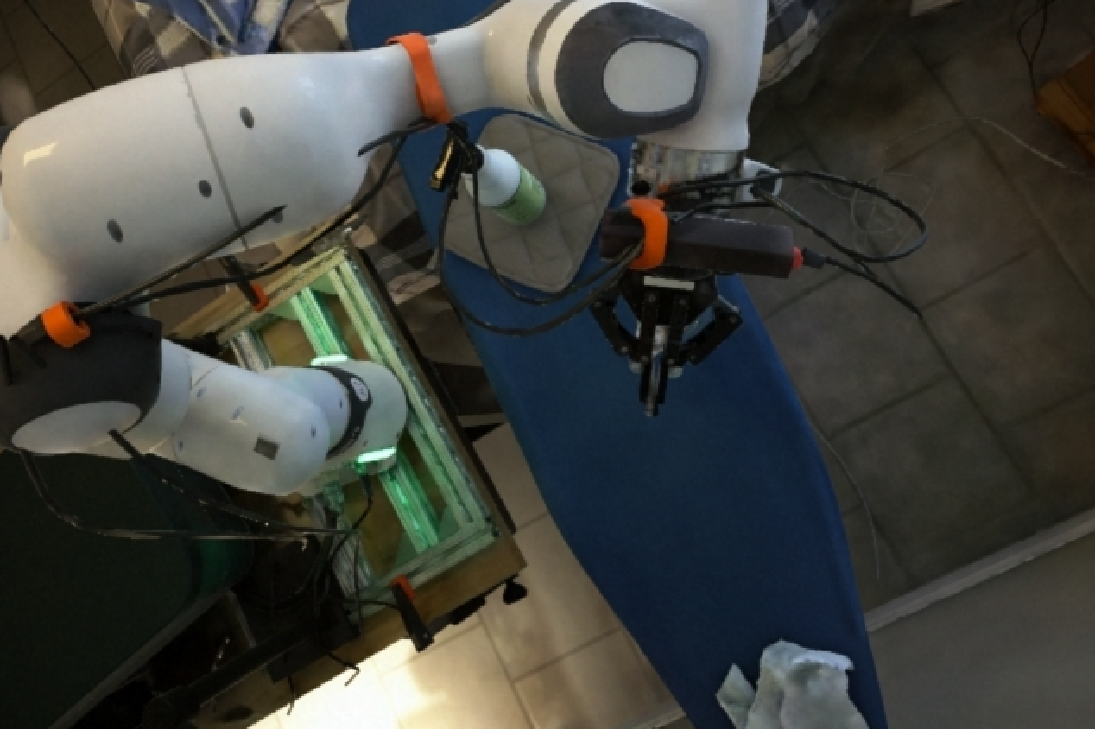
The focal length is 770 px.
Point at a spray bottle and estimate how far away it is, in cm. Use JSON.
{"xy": [524, 194], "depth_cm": 94.9}
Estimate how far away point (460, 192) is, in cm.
106.9
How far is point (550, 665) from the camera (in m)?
1.845
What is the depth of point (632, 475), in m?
0.969
